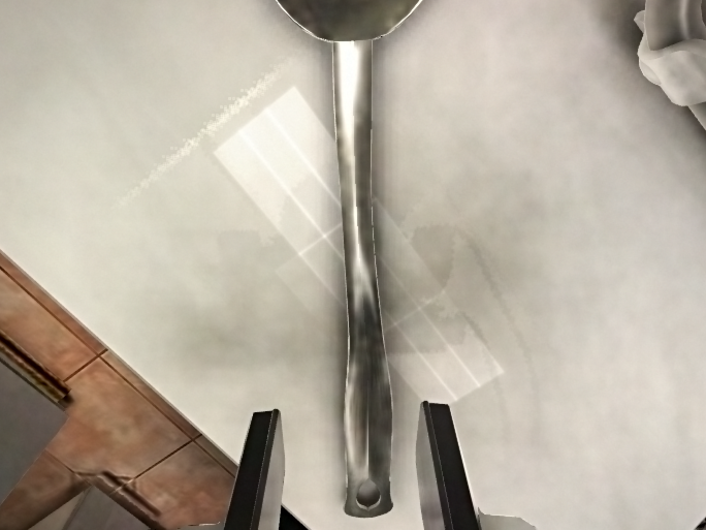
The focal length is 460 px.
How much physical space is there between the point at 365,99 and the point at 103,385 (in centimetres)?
135.5

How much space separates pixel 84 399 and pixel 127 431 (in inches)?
5.78

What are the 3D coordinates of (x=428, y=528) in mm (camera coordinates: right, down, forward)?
(17, 58, 101)

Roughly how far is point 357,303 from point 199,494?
1.50 meters

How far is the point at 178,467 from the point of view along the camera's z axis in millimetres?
1343

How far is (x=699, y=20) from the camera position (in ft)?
0.30

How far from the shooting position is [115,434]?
50.88 inches

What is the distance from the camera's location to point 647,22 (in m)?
0.10

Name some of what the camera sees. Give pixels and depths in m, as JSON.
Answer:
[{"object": "metal utensil", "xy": [327, 2], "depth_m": 0.106}]

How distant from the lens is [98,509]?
126.6 cm

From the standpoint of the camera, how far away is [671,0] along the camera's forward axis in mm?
90

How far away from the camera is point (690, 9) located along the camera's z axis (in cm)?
9.0

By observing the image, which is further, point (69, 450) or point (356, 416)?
point (69, 450)

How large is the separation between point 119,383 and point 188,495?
42.5 centimetres

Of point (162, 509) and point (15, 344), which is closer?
point (15, 344)

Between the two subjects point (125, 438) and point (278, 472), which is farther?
point (125, 438)

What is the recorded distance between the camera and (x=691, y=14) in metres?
0.09

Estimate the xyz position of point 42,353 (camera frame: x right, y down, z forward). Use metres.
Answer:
(-0.802, 0.229, 1.191)
